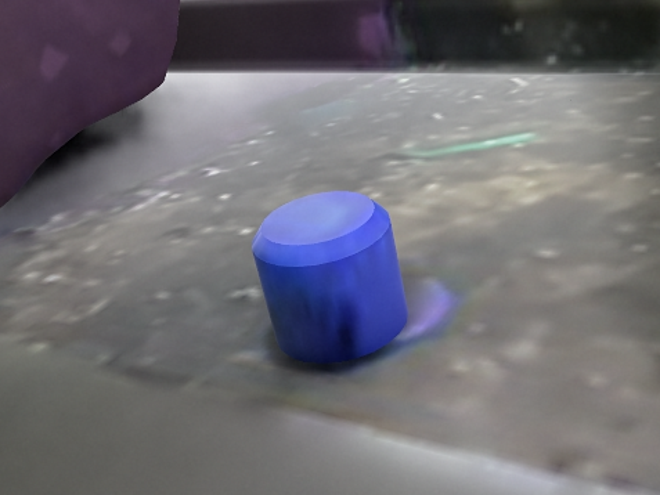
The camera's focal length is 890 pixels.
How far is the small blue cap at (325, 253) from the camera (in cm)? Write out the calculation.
Real size: about 3.3 cm
Endpoints: (311, 195), (352, 359)
Apparent size = sqrt((352 - 311)^2 + (359 - 195)^2) = 169 px
Distance = focal length * real size / apparent size = 890 * 3.3 / 169 = 17.4 cm
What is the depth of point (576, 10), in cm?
29.6
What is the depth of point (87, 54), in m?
0.283
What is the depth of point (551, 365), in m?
0.155
